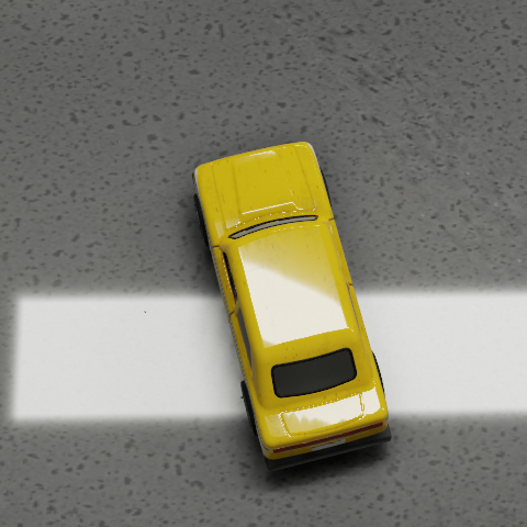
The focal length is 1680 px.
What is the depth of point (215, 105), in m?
0.584
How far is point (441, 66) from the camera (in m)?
0.594
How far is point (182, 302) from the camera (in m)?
0.558
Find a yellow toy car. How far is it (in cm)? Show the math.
Pixel: (324, 368)
Edge pixels: (252, 151), (329, 456)
Size in the image = √((329 − 252)² + (456 − 151)²) = 315 px
True size ≈ 10.3 cm
Distance from the camera = focal length × true size ÷ size in the image = 1680 × 10.3 ÷ 315 = 54.9 cm
